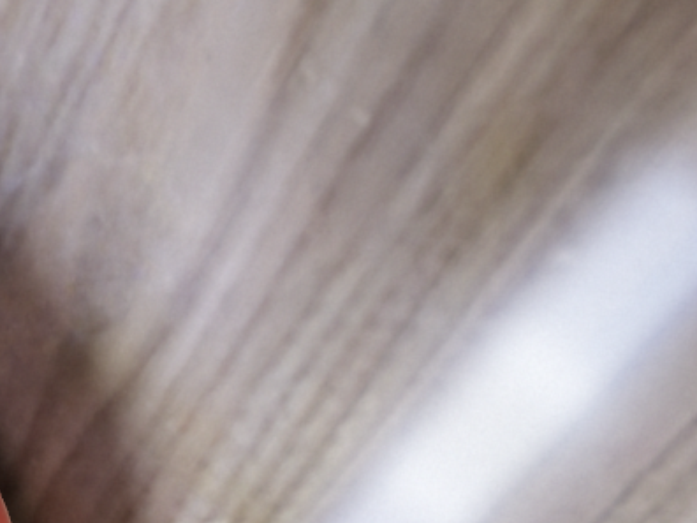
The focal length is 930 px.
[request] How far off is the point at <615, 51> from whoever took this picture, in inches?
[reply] Approximately 5.7 in
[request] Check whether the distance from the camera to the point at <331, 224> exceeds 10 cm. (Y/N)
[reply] Y
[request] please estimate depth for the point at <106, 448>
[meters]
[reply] Approximately 0.210 m
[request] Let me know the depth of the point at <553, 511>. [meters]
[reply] Approximately 0.175 m
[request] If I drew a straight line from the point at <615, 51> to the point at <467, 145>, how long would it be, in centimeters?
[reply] Approximately 2.8 cm
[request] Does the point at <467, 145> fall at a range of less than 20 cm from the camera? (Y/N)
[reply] Y
